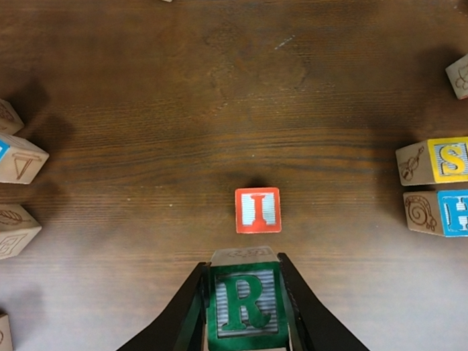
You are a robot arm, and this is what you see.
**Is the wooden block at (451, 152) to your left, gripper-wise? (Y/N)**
N

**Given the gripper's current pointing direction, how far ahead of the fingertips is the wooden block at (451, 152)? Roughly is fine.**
6 cm

